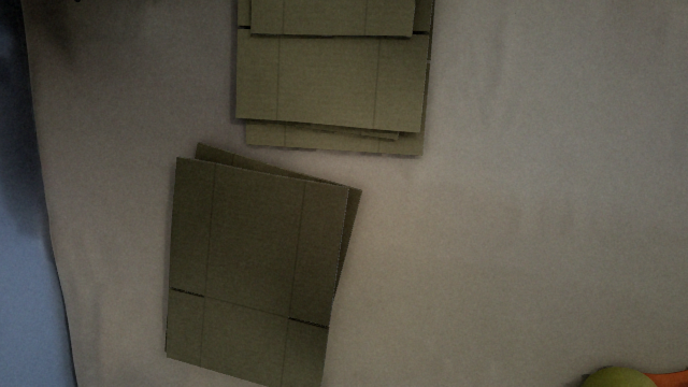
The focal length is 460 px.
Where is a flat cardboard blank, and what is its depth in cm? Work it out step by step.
Location: (341, 92)
Endpoints: (236, 72), (424, 83)
Apparent size = sqrt((424 - 236)^2 + (83 - 72)^2) = 188 px
Real size: about 21.2 cm
Depth = focal length * real size / apparent size = 460 * 21.2 / 188 = 51.9 cm
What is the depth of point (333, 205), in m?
0.51
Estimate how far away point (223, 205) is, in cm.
54.8
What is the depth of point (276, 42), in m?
0.51
